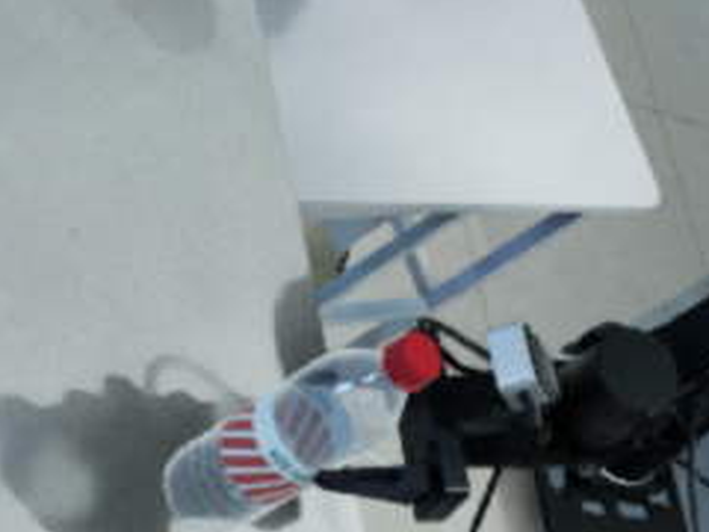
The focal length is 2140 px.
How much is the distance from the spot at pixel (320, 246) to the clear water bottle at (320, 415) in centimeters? 175 centimeters
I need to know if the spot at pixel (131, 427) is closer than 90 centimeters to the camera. no
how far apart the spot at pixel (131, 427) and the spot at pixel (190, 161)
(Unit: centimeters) 25 centimeters
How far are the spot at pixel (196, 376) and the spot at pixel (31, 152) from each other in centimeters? 20 centimeters
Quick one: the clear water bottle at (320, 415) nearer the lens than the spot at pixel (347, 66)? yes
